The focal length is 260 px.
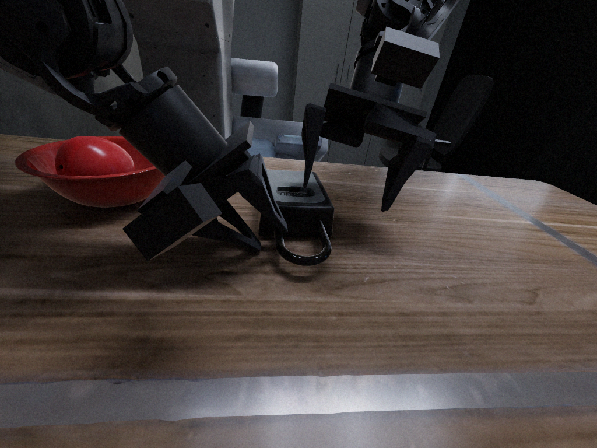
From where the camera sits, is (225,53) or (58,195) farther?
(225,53)

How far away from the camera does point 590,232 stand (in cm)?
40.1

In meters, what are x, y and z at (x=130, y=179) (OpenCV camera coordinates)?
(-0.189, -0.050, 0.288)

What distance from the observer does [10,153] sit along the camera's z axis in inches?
16.67

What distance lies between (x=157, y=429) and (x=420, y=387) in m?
0.161

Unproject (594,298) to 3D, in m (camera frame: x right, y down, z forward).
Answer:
(0.310, 0.078, 0.267)

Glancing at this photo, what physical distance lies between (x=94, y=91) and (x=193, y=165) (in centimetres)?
8.6

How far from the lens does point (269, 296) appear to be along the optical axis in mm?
224

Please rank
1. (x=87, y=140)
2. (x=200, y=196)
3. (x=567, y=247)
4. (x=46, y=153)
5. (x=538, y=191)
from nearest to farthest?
1. (x=200, y=196)
2. (x=87, y=140)
3. (x=46, y=153)
4. (x=567, y=247)
5. (x=538, y=191)

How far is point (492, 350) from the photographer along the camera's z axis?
0.660 ft

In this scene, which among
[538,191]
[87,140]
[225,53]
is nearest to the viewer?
[87,140]

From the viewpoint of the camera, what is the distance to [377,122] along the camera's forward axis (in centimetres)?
25.4

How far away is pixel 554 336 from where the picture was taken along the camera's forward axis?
21.9 cm

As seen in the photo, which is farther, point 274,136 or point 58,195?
point 274,136

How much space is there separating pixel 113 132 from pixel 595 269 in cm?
172.4

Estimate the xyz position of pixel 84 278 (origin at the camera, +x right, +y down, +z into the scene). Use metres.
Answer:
(-0.184, 0.047, 0.219)

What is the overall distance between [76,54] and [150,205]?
9.9cm

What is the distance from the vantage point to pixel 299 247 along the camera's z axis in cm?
28.9

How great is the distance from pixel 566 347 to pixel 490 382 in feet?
0.307

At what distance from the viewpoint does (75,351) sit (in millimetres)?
167

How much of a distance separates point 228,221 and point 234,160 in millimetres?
66

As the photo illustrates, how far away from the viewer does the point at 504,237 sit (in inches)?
14.07

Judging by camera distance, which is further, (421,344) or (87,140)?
(87,140)
